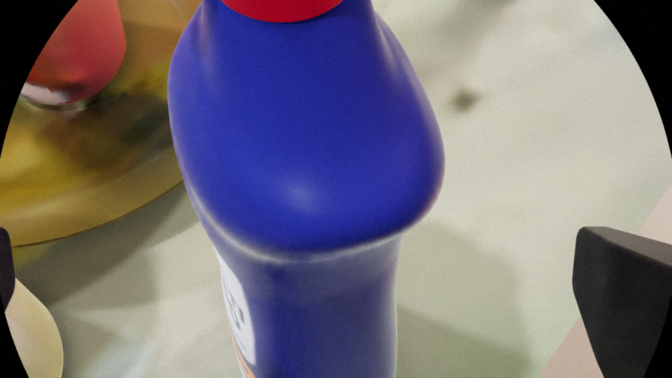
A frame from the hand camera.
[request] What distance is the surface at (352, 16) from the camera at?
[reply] I'd say 12.9 cm.
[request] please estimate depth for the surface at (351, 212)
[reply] Close to 13.0 cm.
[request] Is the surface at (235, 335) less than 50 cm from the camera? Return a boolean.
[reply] True
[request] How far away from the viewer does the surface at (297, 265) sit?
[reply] 15.9 cm from the camera.
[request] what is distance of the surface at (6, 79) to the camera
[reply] About 1.7 cm.
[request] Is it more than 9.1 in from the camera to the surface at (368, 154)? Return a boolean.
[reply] False
